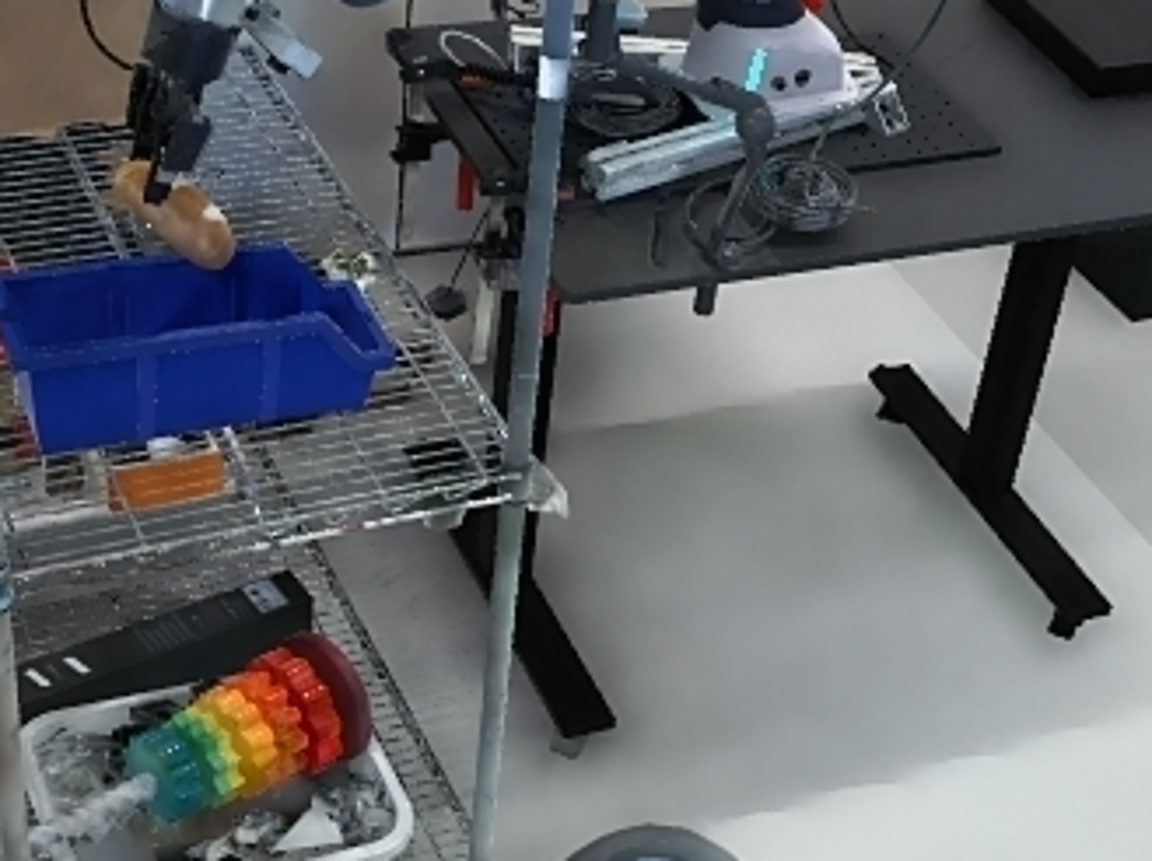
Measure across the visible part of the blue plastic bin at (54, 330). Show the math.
Real size ≈ 37.0 cm
Edges: (10, 366), (374, 312)
Apparent size = √((374 − 10)² + (366 − 312)²) = 368 px
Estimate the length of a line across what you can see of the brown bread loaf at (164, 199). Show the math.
Real size ≈ 13.4 cm
Edges: (126, 161), (227, 262)
Apparent size = √((227 − 126)² + (262 − 161)²) = 143 px
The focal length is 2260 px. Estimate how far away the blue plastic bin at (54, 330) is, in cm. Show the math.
Depth = focal length × real size / apparent size = 2260 × 37.0 / 368 = 227.2 cm
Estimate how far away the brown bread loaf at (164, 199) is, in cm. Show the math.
Depth = focal length × real size / apparent size = 2260 × 13.4 / 143 = 211.8 cm
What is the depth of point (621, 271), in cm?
248.0
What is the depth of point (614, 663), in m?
3.083
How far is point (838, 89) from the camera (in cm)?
275.9
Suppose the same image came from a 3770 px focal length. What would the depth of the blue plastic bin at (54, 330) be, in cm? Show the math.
Depth = focal length × real size / apparent size = 3770 × 37.0 / 368 = 379.0 cm
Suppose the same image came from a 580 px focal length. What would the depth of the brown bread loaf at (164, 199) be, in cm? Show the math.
Depth = focal length × real size / apparent size = 580 × 13.4 / 143 = 54.3 cm
